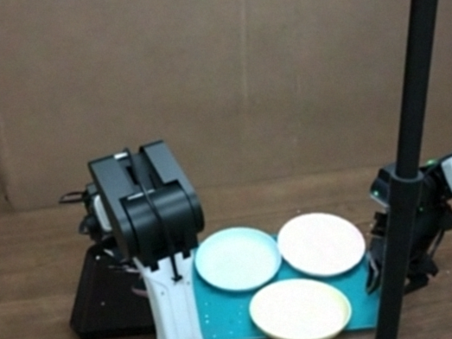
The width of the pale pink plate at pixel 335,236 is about 18.4 cm.
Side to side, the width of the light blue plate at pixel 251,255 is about 18.4 cm.
